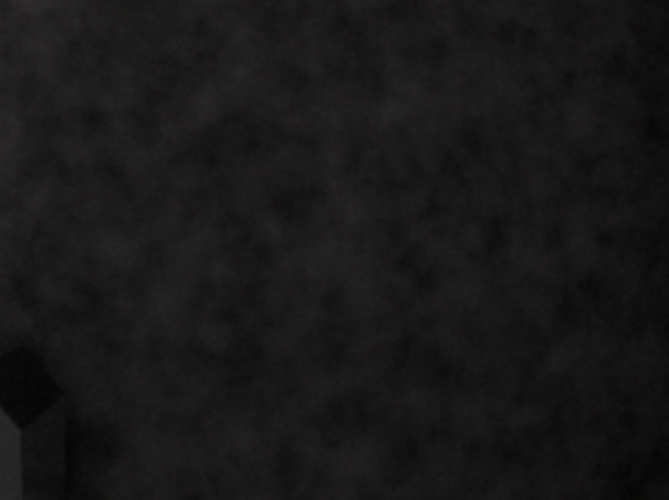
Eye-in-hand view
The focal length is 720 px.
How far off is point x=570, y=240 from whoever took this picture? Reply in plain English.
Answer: The distance between the lens and point x=570, y=240 is 1045 millimetres.
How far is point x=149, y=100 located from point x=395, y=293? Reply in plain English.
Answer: A string stretched from point x=149, y=100 to point x=395, y=293 would measure 435 millimetres.
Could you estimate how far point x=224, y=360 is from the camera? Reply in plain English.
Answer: Relative to the camera, point x=224, y=360 sits at a depth of 979 millimetres.
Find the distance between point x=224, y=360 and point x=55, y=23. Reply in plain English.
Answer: The distance of point x=224, y=360 from point x=55, y=23 is about 537 millimetres.
